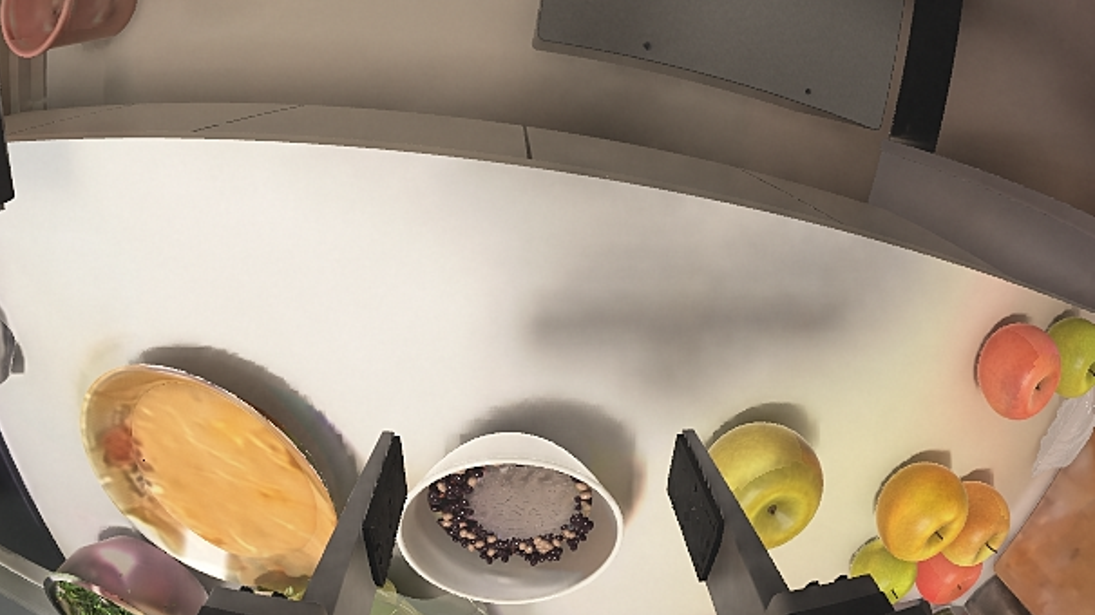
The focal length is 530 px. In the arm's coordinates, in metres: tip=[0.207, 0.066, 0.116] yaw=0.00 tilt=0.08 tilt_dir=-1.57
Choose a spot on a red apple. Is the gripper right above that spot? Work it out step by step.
Red apple: pixel (1027, 375)
Where the gripper would land: (530, 307)
Error right in the image ≈ 0.333 m
Error up in the image ≈ -0.020 m
Image right, in the arm's axes = (cos(yaw), sin(yaw)) = (cos(0.00), sin(0.00)) = (1.000, 0.000)
Image up, in the arm's axes = (-sin(yaw), cos(yaw)) = (0.000, 1.000)
Move = error right × image right + error up × image up = 0.333 × (1.000, 0.000) + (-0.020) × (0.000, 1.000) = (0.333, -0.020) m
New position = tip + move = (0.207, 0.066) + (0.333, -0.020) = (0.540, 0.046) m
Length of the move = √(0.333² + (-0.020)²) = 0.334 m
Lined up (within 0.02 m)? 0.334 ≥ 0.02, so no
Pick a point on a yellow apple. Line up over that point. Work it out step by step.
Yellow apple: pixel (933, 498)
Where the gripper would land: (530, 307)
Error right in the image ≈ 0.294 m
Error up in the image ≈ -0.125 m
Image right, in the arm's axes = (cos(yaw), sin(yaw)) = (cos(0.00), sin(0.00)) = (1.000, 0.000)
Image up, in the arm's axes = (-sin(yaw), cos(yaw)) = (0.000, 1.000)
Move = error right × image right + error up × image up = 0.294 × (1.000, 0.000) + (-0.125) × (0.000, 1.000) = (0.294, -0.125) m
New position = tip + move = (0.207, 0.066) + (0.294, -0.125) = (0.501, -0.059) m
Length of the move = √(0.294² + (-0.125)²) = 0.319 m
Lined up before the move (within 0.02 m)? 0.319 ≥ 0.02, so no
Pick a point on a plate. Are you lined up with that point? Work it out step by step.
Plate: pixel (145, 458)
Where the gripper would land: (530, 307)
Error right in the image ≈ -0.269 m
Error up in the image ≈ -0.107 m
Image right, in the arm's axes = (cos(yaw), sin(yaw)) = (cos(0.00), sin(0.00)) = (1.000, 0.000)
Image up, in the arm's axes = (-sin(yaw), cos(yaw)) = (0.000, 1.000)
Move = error right × image right + error up × image up = -0.269 × (1.000, 0.000) + (-0.107) × (0.000, 1.000) = (-0.269, -0.107) m
New position = tip + move = (0.207, 0.066) + (-0.269, -0.107) = (-0.062, -0.041) m
Length of the move = √((-0.269)² + (-0.107)²) = 0.289 m
Lined up (within 0.02 m)? 0.289 ≥ 0.02, so no
